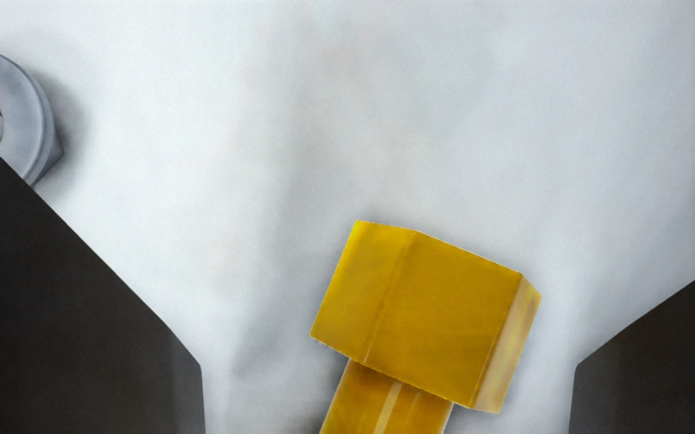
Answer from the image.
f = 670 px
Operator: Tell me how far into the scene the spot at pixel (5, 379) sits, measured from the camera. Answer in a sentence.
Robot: Along the camera's viewing axis, the spot at pixel (5, 379) is 4 centimeters out.
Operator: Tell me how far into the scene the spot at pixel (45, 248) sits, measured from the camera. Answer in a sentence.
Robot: Along the camera's viewing axis, the spot at pixel (45, 248) is 5 centimeters out.
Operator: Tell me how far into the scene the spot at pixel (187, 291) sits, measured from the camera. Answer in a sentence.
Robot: Along the camera's viewing axis, the spot at pixel (187, 291) is 11 centimeters out.
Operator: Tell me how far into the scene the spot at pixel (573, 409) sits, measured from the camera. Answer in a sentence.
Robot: Along the camera's viewing axis, the spot at pixel (573, 409) is 9 centimeters out.
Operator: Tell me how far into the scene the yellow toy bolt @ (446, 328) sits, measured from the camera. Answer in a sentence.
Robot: Along the camera's viewing axis, the yellow toy bolt @ (446, 328) is 8 centimeters out.
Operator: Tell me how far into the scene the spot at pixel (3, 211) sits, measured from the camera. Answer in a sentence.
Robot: Along the camera's viewing axis, the spot at pixel (3, 211) is 4 centimeters out.
